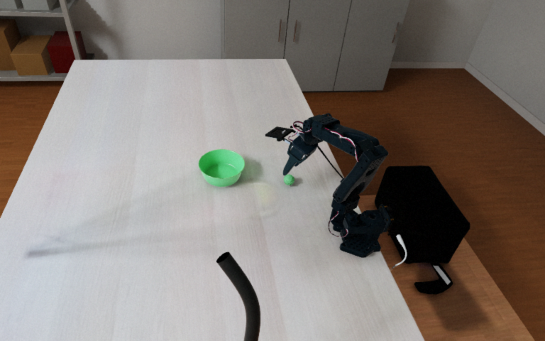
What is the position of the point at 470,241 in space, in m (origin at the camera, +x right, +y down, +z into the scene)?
(0.964, 0.344, 1.826)

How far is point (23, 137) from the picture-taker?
2.16 meters

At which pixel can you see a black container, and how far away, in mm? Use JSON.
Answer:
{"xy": [412, 198], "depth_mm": 1637}

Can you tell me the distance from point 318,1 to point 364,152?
1960 millimetres

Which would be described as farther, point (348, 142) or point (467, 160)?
point (467, 160)

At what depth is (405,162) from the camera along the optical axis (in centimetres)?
226.6

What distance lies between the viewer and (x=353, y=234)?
0.81 metres

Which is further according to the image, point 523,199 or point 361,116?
point 361,116

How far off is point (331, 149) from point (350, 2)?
0.95 m

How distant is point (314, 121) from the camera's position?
76.5cm

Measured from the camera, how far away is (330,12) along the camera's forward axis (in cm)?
239.6

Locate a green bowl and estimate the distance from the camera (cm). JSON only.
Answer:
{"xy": [224, 167], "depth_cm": 98.0}

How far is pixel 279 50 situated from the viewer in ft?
8.23

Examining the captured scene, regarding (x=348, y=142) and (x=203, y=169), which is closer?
(x=348, y=142)

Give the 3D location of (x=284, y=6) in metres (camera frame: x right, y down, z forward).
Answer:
(0.077, -1.020, 2.323)

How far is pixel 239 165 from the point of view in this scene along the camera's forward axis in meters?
0.96

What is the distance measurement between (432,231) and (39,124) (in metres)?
2.25

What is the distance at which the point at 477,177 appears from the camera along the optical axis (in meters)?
2.21

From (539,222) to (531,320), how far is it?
2.125 feet
